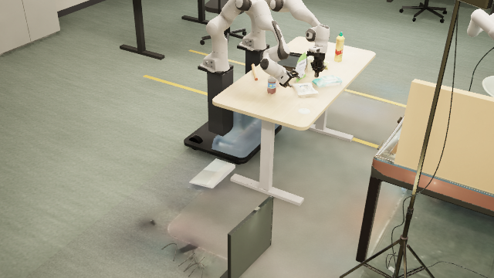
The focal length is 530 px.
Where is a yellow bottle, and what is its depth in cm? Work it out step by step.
Position in the image: (339, 42)
Edges: (337, 62), (340, 36)
Span in pixels = √((340 − 337)² + (62 − 36)²) = 26 px
Real span ≈ 20.2 cm
Depth = focal length × real span / span in pixels = 530 × 20.2 / 26 = 411.8 cm
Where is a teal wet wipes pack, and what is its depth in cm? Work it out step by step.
Position in the image: (330, 79)
Edges: (312, 82), (341, 79)
Span in pixels = √((341 − 312)² + (82 − 79)²) = 29 px
Real span ≈ 20.5 cm
Depth = focal length × real span / span in pixels = 530 × 20.5 / 29 = 374.7 cm
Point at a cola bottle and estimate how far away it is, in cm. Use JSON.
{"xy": [271, 79], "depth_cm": 353.3}
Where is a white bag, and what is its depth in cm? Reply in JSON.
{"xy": [305, 90], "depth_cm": 358.3}
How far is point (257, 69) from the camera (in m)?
3.936
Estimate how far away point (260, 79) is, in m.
3.803
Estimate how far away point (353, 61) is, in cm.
409.4
